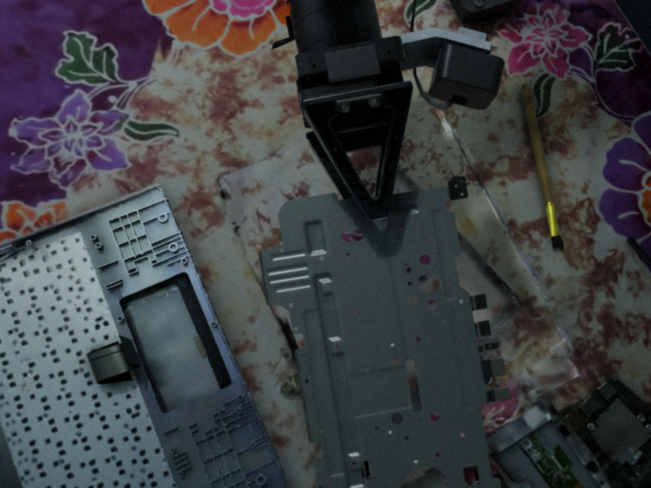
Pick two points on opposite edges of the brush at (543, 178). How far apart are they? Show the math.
True span ≈ 17.0 cm
Edge pixels: (523, 83), (558, 248)
Span in pixels = √((558 − 523)² + (248 − 83)²) = 169 px
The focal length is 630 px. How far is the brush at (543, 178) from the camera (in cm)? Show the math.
Distance from the camera = focal length × true span ÷ span in pixels = 630 × 17.0 ÷ 169 = 63.4 cm
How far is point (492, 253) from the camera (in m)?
0.59
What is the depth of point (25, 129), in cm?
59.7
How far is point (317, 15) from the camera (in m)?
0.40
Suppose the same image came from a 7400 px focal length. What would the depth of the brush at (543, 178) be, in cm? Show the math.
Distance from the camera = focal length × true span ÷ span in pixels = 7400 × 17.0 ÷ 169 = 744.4 cm
